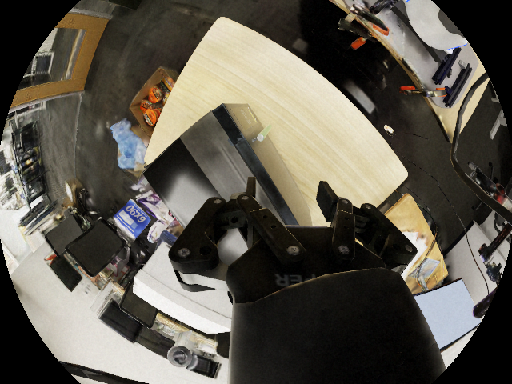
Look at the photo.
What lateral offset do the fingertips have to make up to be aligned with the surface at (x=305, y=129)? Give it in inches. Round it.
right: 5
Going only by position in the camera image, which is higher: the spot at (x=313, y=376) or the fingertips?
The fingertips
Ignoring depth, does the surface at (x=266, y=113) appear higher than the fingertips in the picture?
Yes
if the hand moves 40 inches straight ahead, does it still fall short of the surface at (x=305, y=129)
No
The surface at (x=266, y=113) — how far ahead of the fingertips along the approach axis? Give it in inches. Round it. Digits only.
17
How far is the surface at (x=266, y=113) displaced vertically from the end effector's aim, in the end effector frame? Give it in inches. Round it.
up: 2
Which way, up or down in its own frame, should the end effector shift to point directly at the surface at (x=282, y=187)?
down
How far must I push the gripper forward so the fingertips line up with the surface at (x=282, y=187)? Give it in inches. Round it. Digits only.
8
